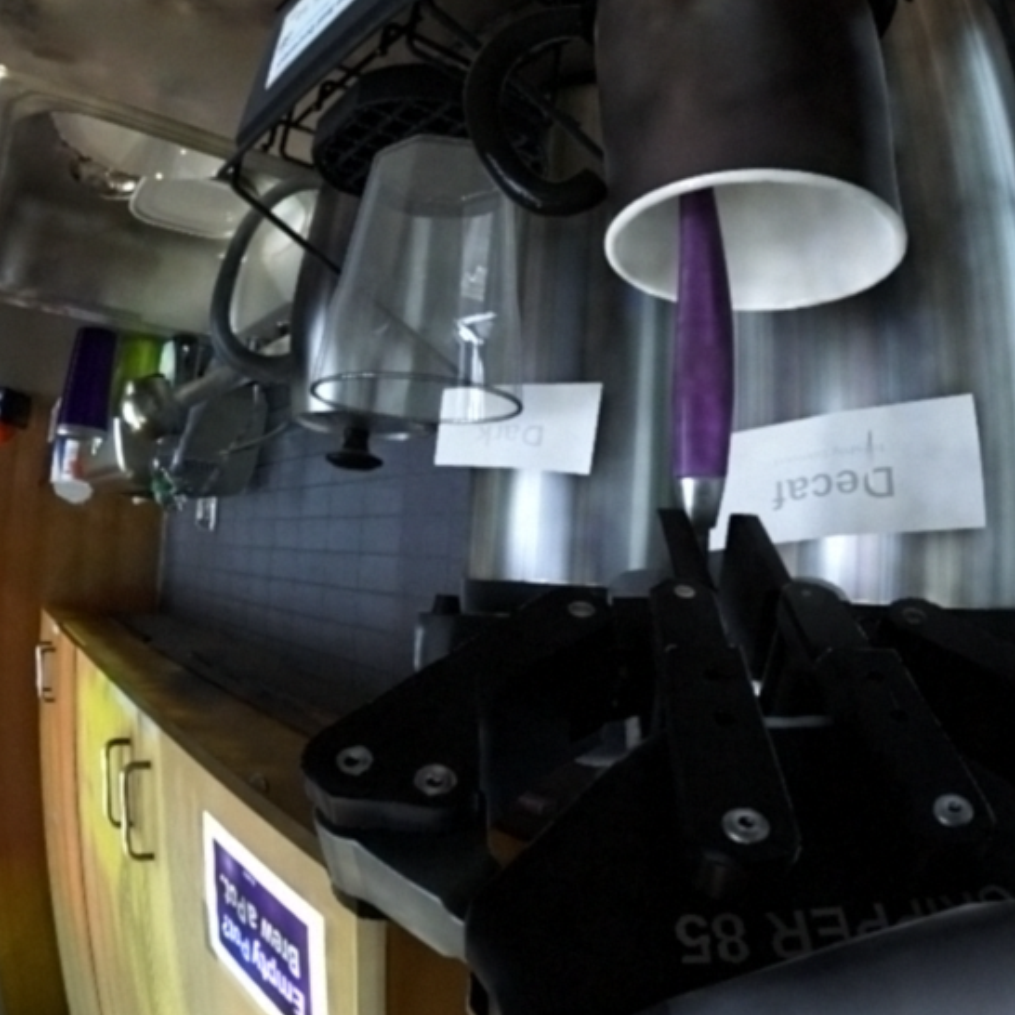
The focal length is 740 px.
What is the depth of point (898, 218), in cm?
15.4
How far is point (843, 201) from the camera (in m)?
0.200
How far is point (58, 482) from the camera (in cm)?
132.8
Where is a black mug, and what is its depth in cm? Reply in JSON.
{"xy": [785, 112], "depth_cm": 14.4}
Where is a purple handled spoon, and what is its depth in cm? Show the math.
Pixel: (711, 443)
Edges: (673, 375), (733, 375)
Span in pixels = 733 − 673 = 60 px
Physical span ≈ 1.4 cm
Distance from the camera = focal length × physical span ÷ span in pixels = 740 × 1.4 ÷ 60 = 17.3 cm
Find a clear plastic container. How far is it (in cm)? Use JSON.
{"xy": [383, 354], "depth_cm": 26.9}
